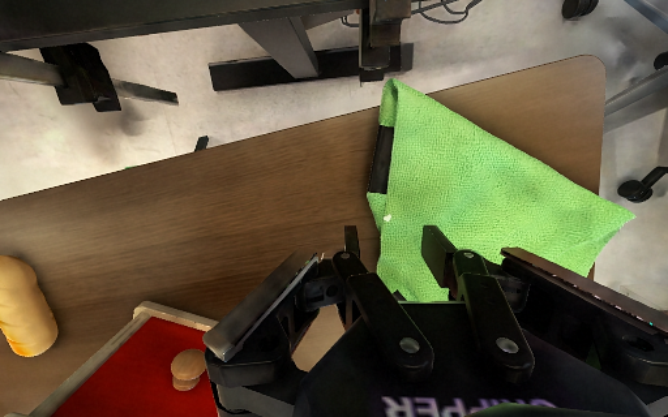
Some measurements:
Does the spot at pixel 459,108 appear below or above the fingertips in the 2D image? In the 2D image, the spot at pixel 459,108 is above the fingertips.
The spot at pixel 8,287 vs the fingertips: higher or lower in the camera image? The spot at pixel 8,287 is lower in the camera image.
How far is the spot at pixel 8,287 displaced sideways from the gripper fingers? Roughly 30.6 cm to the left for the spot at pixel 8,287.
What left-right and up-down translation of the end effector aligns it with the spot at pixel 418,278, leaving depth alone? Approximately 3.4 cm to the right and 5.3 cm down.
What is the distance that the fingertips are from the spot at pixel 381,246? About 3.9 cm straight-line.
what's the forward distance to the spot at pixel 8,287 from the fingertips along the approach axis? Roughly 2.4 cm.
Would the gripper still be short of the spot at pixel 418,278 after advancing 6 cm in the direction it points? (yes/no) no
